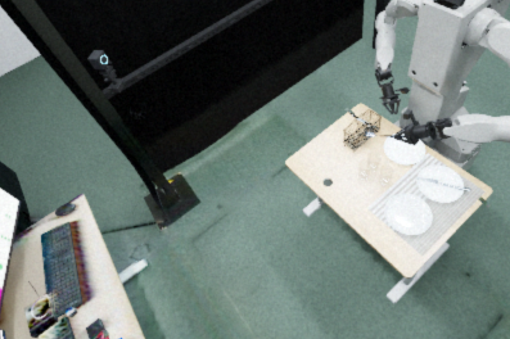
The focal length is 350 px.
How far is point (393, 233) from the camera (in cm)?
157.5
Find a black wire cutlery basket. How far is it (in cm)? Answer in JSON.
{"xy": [355, 147], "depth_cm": 181.9}
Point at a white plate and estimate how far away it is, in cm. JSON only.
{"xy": [419, 213], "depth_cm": 160.1}
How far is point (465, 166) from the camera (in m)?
2.222
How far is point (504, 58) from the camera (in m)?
1.371
